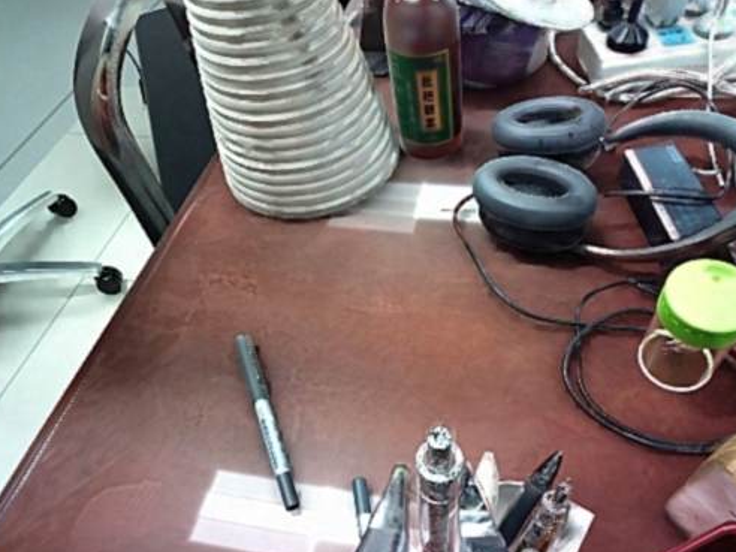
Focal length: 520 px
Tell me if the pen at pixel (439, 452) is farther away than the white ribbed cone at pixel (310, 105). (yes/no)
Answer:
No.
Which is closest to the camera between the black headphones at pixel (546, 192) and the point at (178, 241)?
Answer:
The black headphones at pixel (546, 192).
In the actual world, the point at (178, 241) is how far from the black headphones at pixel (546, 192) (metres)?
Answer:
0.317 meters.
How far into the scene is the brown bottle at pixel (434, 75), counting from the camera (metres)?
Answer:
0.437 meters.
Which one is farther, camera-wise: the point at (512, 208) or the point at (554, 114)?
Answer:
The point at (554, 114).
